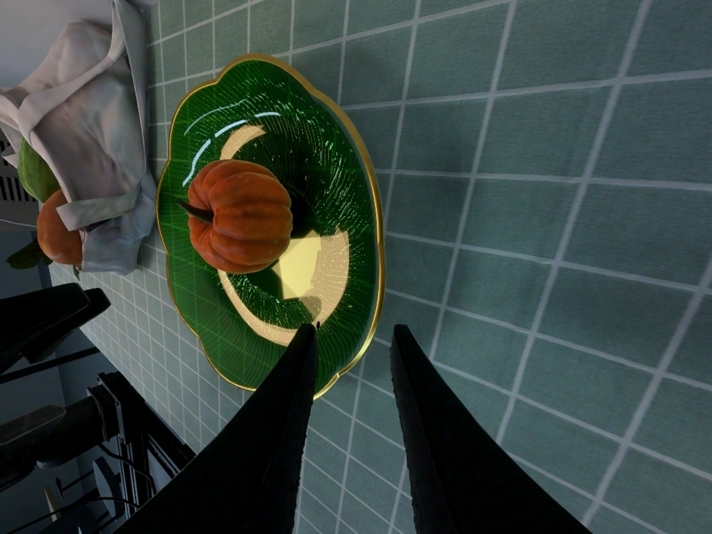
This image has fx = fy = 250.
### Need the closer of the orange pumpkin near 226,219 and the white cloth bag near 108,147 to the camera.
The orange pumpkin sits closer.

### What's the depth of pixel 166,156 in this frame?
Close to 29.1 centimetres.

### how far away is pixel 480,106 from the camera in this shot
Approximately 12.9 centimetres.

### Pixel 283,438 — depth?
6.1 centimetres.

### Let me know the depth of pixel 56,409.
About 25.0 centimetres from the camera.

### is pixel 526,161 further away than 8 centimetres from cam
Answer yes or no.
yes

